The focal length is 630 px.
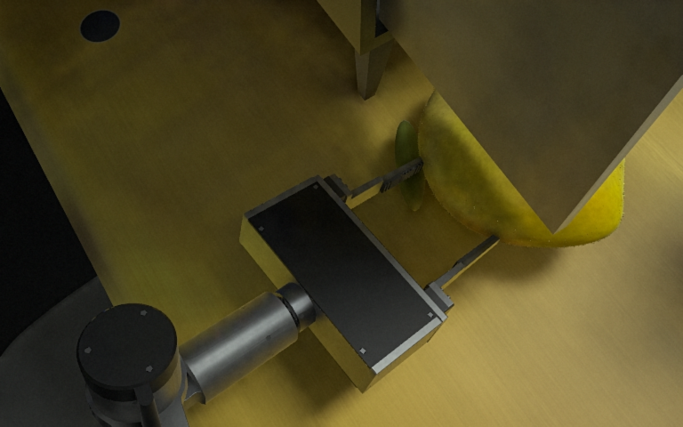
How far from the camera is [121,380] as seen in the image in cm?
33.7

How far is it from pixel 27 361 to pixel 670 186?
4.190 ft

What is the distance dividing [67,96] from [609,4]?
59.3 centimetres

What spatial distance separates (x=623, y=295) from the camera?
59.4cm

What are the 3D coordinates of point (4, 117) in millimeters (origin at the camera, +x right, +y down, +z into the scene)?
(-481, -136, 899)

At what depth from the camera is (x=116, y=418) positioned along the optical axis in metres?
0.367

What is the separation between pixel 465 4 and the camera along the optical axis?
426 millimetres

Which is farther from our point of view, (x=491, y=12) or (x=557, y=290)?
(x=557, y=290)

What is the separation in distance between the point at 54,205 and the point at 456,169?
0.845 metres

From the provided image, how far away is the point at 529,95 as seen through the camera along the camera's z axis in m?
0.414

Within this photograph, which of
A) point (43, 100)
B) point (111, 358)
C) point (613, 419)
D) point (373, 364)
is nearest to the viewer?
point (111, 358)

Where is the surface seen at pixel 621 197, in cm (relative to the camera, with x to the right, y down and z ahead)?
(23.3, -1.3, 52.5)

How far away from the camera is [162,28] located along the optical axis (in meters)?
0.739

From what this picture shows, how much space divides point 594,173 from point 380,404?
287 millimetres

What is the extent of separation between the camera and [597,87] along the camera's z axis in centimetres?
34.9

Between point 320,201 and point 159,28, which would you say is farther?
point 159,28

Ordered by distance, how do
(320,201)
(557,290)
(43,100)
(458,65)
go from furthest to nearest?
(43,100), (557,290), (320,201), (458,65)

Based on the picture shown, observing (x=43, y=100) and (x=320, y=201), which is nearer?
(x=320, y=201)

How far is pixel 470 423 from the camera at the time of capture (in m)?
0.555

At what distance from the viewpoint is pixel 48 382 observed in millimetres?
1328

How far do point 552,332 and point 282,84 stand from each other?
38.3 centimetres

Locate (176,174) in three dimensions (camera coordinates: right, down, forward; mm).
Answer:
(-173, -41, 663)

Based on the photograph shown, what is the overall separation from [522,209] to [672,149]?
237mm
